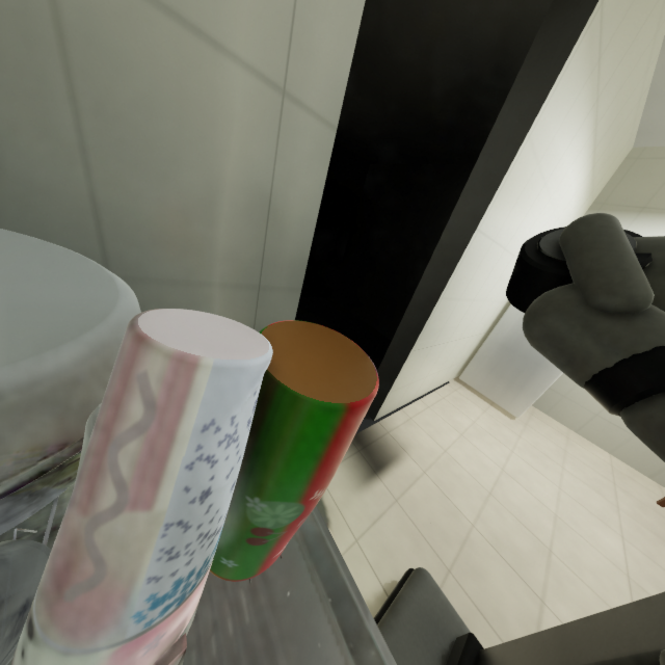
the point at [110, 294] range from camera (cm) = 16
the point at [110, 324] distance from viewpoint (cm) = 14
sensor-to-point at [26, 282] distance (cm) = 14
